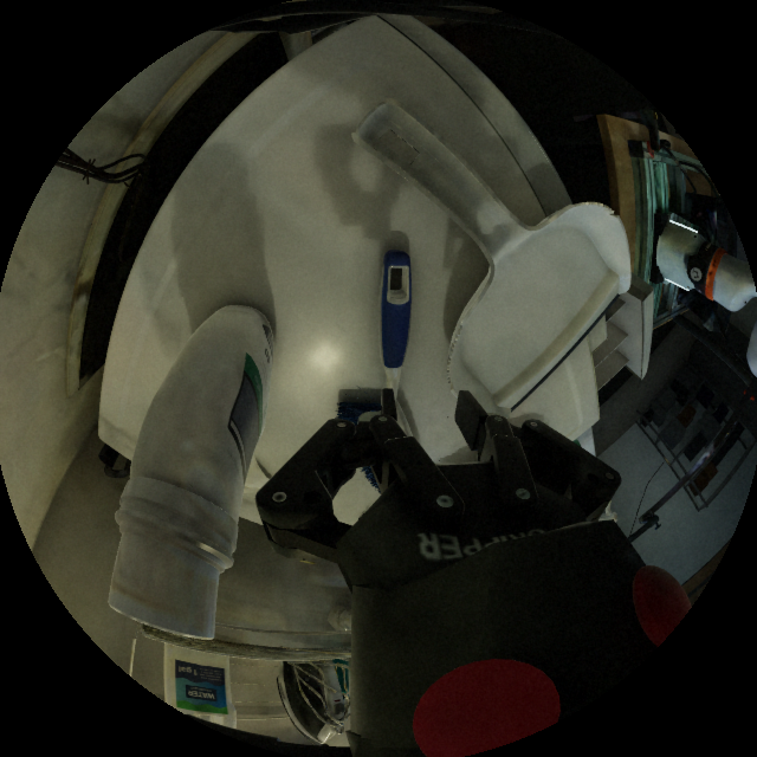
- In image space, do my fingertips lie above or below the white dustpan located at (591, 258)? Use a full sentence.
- The fingertips appear below the white dustpan located at (591, 258) in the frame.
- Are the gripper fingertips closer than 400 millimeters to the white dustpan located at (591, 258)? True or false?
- True.
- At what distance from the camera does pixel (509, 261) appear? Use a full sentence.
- Pixel (509, 261) appears at a camera distance of 208 millimeters.
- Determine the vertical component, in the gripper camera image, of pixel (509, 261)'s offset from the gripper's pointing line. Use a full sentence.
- In the gripper frame, the vertical correction needed to align with pixel (509, 261) is 99 millimeters up.
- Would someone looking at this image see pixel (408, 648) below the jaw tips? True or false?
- True.
